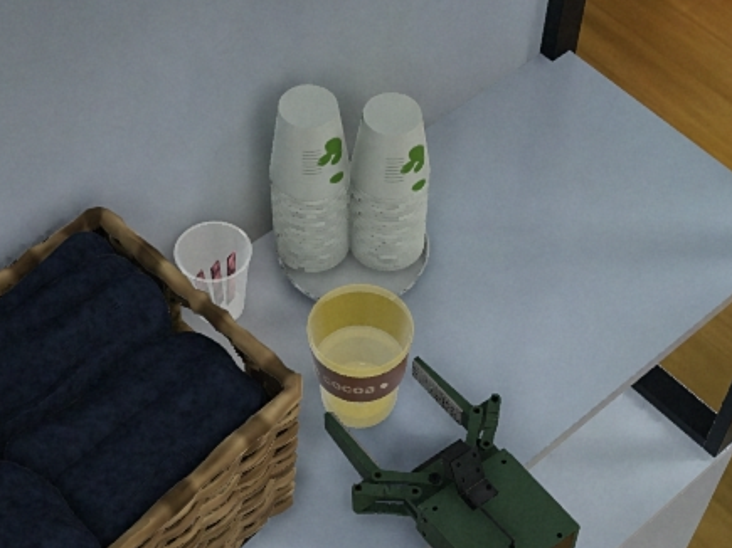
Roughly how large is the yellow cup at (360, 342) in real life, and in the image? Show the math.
True size ≈ 12.9 cm
Edges: (360, 284), (360, 428)
Size in pixels = 428 - 284 = 144 px
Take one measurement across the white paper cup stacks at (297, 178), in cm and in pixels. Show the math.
True size ≈ 7.1 cm
Edges: (269, 178), (350, 178)
Size in pixels = 350 - 269 = 81 px
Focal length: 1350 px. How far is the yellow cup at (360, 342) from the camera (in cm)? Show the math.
Depth = focal length · true size / size in pixels = 1350 · 12.9 / 144 = 120.9 cm
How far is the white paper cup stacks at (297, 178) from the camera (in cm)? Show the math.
Depth = focal length · true size / size in pixels = 1350 · 7.1 / 81 = 118.3 cm
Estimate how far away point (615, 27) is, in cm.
292.1
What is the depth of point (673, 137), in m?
1.39
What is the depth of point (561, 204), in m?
1.34
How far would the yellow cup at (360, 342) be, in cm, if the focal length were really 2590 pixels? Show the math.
Depth = focal length · true size / size in pixels = 2590 · 12.9 / 144 = 232.0 cm
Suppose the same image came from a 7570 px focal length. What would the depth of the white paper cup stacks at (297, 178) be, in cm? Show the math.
Depth = focal length · true size / size in pixels = 7570 · 7.1 / 81 = 663.5 cm
